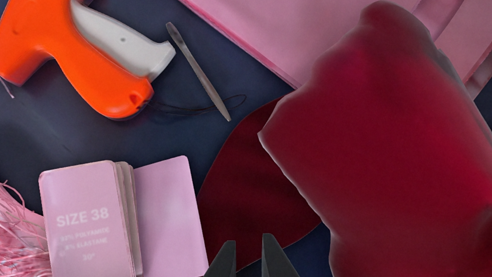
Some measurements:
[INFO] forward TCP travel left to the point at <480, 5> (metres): 0.214
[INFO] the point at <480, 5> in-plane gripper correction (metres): right 0.181, up 0.050
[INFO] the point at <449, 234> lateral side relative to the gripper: right
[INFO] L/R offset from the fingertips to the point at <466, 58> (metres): right 0.167
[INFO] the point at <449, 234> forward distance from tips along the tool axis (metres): 0.014
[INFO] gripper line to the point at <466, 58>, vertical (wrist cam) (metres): up 0.016
